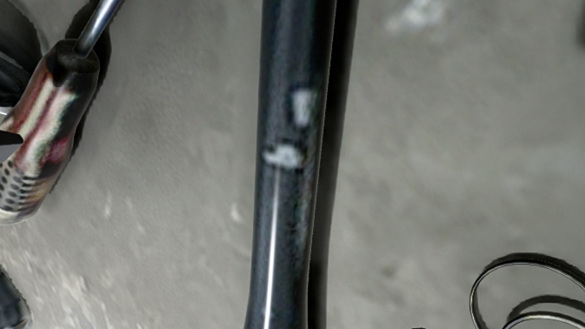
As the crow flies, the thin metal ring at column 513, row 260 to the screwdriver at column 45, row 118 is 8in.
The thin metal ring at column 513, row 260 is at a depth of 6in.
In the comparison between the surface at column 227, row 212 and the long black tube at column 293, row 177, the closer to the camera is the long black tube at column 293, row 177.
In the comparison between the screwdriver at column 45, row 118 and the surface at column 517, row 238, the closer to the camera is the surface at column 517, row 238.
